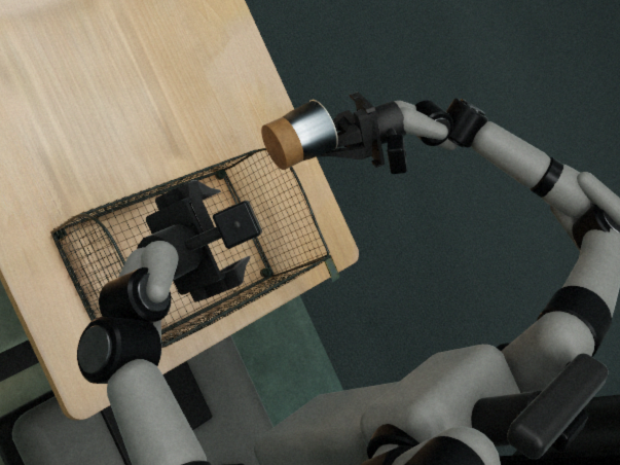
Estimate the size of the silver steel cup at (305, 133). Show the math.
Physical size ≈ 10.5 cm
Endpoints: (268, 152), (332, 120)
Size in the image = √((332 - 268)² + (152 - 120)²) = 72 px
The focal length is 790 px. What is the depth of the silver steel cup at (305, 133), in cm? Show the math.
Distance from the camera = focal length · physical size / size in the image = 790 · 10.5 / 72 = 115.2 cm
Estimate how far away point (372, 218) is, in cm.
236.2
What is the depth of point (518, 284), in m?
2.743
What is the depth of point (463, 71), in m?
2.877
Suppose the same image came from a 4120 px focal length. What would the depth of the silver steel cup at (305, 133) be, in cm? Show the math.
Distance from the camera = focal length · physical size / size in the image = 4120 · 10.5 / 72 = 600.8 cm
